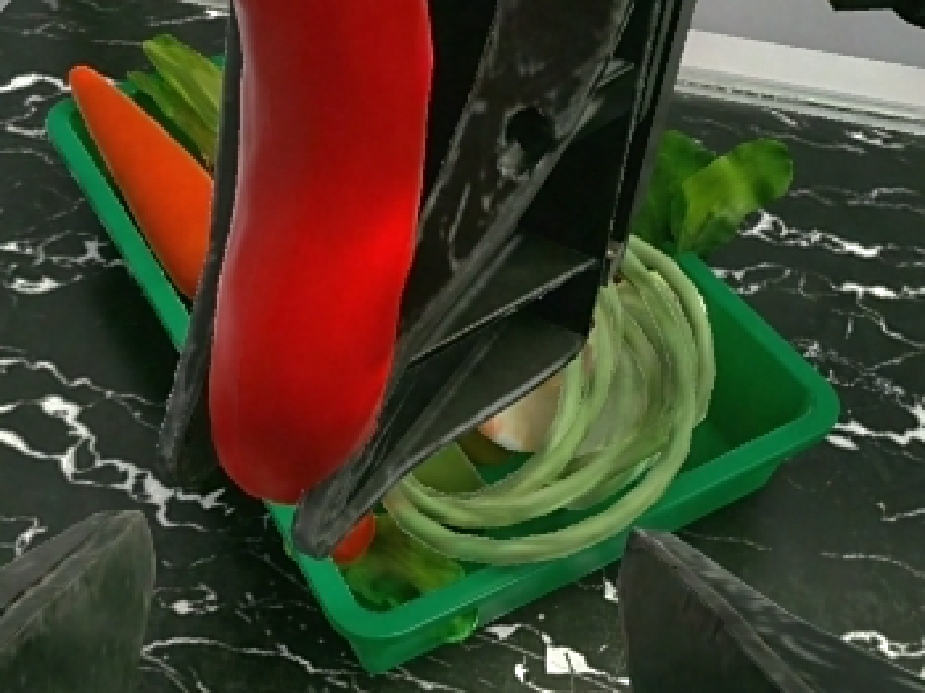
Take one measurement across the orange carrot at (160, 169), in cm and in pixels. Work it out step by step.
Real size ≈ 3.8 cm
Edges: (122, 191), (189, 154)
Size in pixels = √((189 − 122)² + (191 − 154)²) = 77 px
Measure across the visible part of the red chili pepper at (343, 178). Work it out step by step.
Real size ≈ 2.6 cm
Edges: (238, 181), (422, 176)
Size in pixels = √((422 − 238)² + (181 − 176)²) = 184 px
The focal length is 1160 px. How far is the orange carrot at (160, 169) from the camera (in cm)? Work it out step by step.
Depth = focal length × real size / size in pixels = 1160 × 3.8 / 77 = 57.2 cm
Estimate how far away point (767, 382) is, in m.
0.528
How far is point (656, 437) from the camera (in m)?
0.473
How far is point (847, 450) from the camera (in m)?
0.571
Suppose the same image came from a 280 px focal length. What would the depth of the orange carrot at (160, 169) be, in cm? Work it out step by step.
Depth = focal length × real size / size in pixels = 280 × 3.8 / 77 = 13.8 cm
